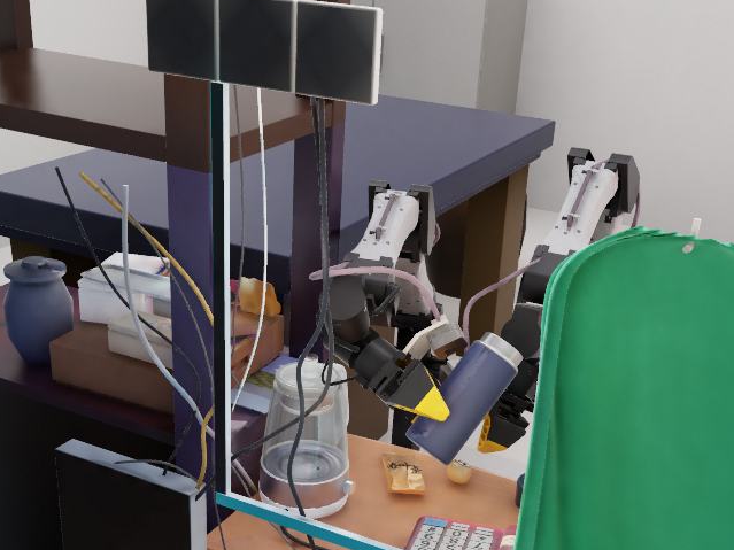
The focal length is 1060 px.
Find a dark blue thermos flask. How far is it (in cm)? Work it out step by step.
Pixel: (478, 371)
Edges: (425, 451), (507, 342)
Span in the image = √((507 − 425)² + (451 − 342)²) = 136 px
Actual span ≈ 16.4 cm
Distance = focal length × actual span / span in the image = 1060 × 16.4 / 136 = 127.8 cm
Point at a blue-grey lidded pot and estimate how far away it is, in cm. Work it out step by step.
Pixel: (48, 307)
Edges: (30, 256), (47, 363)
Span in the image = √((47 − 30)² + (363 − 256)²) = 108 px
Actual span ≈ 16.1 cm
Distance = focal length × actual span / span in the image = 1060 × 16.1 / 108 = 158.0 cm
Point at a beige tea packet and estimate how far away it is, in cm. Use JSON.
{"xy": [398, 474], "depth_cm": 152.4}
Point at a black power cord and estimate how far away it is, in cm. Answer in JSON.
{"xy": [293, 490], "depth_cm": 123.4}
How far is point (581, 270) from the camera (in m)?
1.024
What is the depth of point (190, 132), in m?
1.218
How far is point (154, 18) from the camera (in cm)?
106.8
